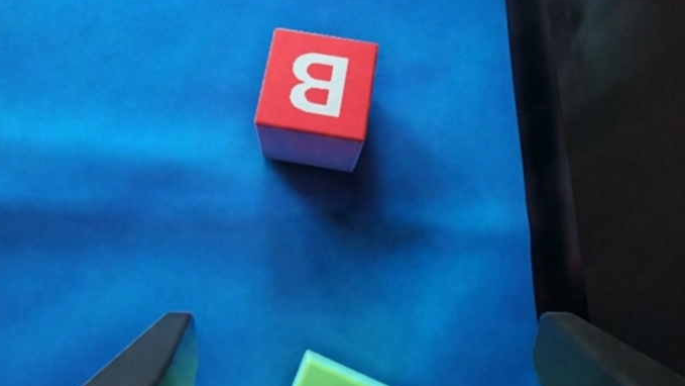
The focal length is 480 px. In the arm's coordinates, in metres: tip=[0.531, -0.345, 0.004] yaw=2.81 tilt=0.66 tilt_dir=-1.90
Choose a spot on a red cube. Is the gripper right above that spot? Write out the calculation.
Red cube: pixel (307, 91)
Where the gripper would land: (336, 325)
Gap right in the image ≈ -0.008 m
Gap up in the image ≈ 0.061 m
Image right, in the arm's axes = (cos(yaw), sin(yaw)) = (cos(2.81), sin(2.81)) = (-0.946, 0.326)
Image up, in the arm's axes = (-sin(yaw), cos(yaw)) = (-0.326, -0.946)
Move = gap right * image right + gap up * image up = -0.008 * (-0.946, 0.326) + 0.061 * (-0.326, -0.946) = (-0.012, -0.060) m
New position = tip + move = (0.531, -0.345) + (-0.012, -0.060) = (0.519, -0.405) m
Distance to move = sqrt((-0.012)^2 + (-0.060)^2) = 0.061 m
Lined up (within 0.02 m)? 0.061 >= 0.02, so no
